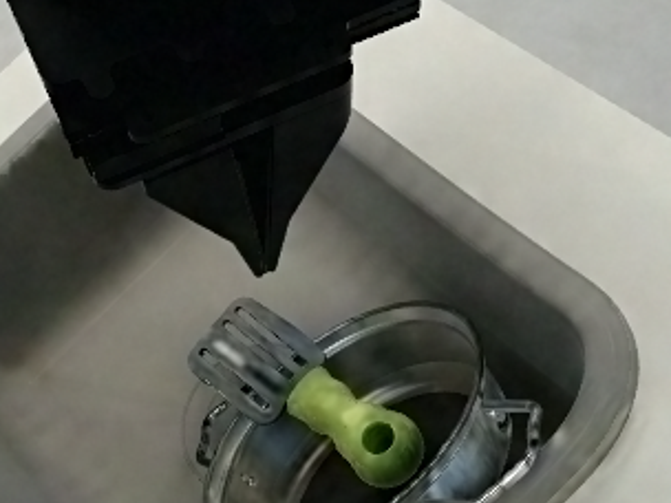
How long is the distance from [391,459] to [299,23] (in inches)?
6.53

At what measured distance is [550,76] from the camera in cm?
42.2

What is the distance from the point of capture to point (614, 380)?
1.176 feet

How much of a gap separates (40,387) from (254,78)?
0.269m

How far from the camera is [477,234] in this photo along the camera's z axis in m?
0.395

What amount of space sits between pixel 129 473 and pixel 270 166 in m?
0.206

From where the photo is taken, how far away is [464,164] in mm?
416

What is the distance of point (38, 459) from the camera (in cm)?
48.2

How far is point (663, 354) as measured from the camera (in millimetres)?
364

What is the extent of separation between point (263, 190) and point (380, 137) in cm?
11.2

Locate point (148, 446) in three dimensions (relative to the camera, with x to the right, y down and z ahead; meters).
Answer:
(-0.067, 0.071, 0.481)

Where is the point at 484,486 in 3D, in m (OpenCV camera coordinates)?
(0.042, 0.066, 0.382)

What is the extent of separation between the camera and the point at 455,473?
374 mm

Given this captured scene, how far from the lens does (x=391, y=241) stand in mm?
458
